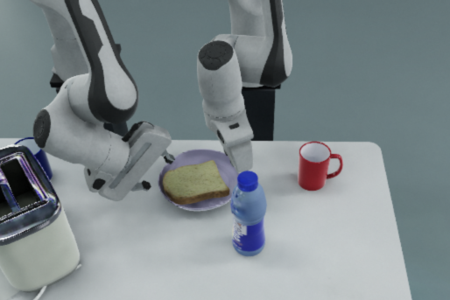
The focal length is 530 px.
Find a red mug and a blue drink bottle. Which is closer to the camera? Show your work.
Red mug: at (313, 153), depth ~ 124.9 cm
Blue drink bottle: at (254, 243), depth ~ 109.5 cm
Compare the depths: 109.5 < 124.9
Closer: blue drink bottle
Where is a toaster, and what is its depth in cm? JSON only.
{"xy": [49, 255], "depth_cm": 102.5}
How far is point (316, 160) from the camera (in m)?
1.264
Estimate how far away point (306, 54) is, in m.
2.791
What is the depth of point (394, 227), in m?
1.178
